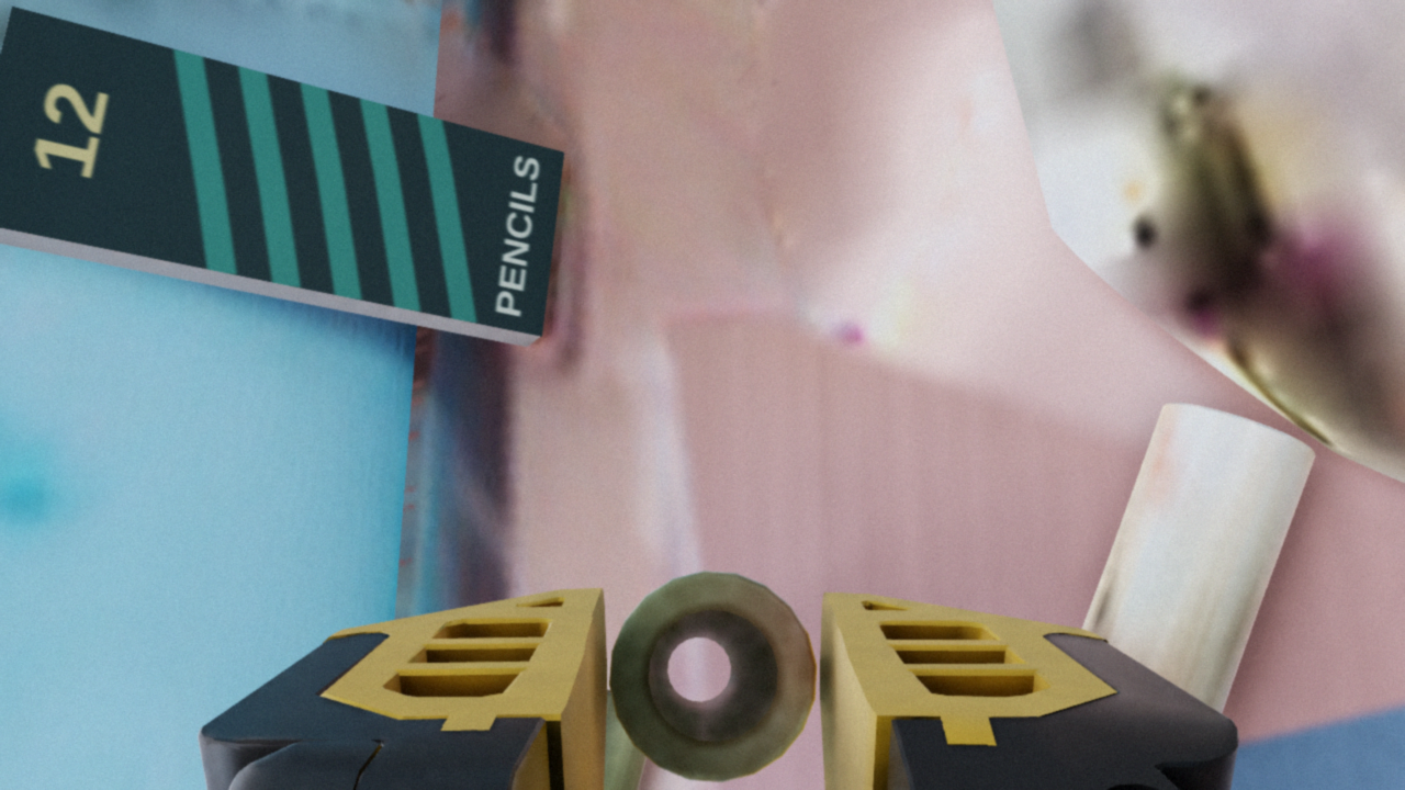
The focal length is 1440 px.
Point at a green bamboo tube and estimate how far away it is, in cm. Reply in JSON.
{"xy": [763, 687], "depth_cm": 17.6}
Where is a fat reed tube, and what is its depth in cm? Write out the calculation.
Pixel: (1177, 614)
Edges: (1120, 524), (1269, 578)
Span in the image = √((1269 − 1120)² + (578 − 524)²) = 158 px
Actual span ≈ 2.9 cm
Distance = focal length × actual span / span in the image = 1440 × 2.9 / 158 = 26.4 cm
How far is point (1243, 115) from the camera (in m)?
0.319
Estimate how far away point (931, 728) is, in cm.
10.6
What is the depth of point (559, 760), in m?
0.110
